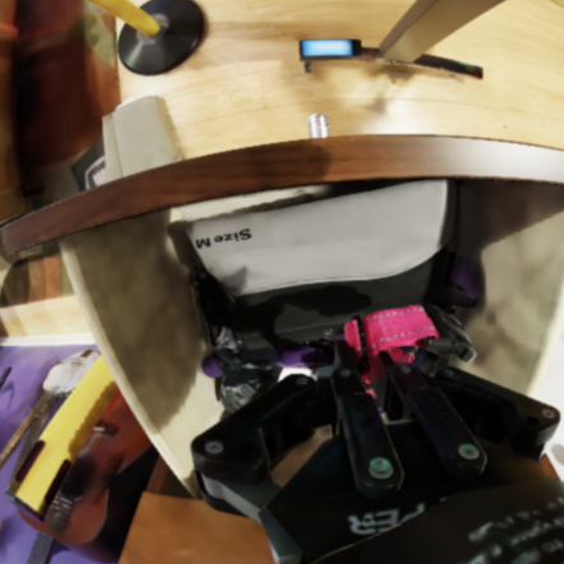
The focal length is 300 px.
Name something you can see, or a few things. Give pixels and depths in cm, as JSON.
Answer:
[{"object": "yellow stanchion post", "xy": [180, 29], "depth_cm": 76.3}, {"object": "grey black pouch", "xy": [335, 265], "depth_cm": 19.7}]

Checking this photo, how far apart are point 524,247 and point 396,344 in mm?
127

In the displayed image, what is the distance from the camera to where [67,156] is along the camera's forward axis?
999 millimetres

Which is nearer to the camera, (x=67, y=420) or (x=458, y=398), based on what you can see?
(x=458, y=398)

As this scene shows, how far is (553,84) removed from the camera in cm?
70.1

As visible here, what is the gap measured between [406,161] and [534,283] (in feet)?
0.476

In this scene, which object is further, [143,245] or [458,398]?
[143,245]

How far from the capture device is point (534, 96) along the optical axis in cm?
75.1

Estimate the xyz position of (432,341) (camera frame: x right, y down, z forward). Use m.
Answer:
(0.072, 0.028, 0.129)

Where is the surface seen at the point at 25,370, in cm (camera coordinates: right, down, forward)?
(-133.7, 43.3, 111.9)

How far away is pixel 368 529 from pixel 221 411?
0.311 m

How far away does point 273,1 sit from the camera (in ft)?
2.435

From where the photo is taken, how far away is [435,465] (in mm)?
64

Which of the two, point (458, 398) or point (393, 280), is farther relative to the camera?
point (393, 280)

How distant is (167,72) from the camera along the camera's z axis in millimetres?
871

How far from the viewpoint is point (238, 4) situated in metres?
0.751

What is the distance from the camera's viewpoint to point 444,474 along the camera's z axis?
0.060 metres

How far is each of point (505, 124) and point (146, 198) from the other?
4.267 feet
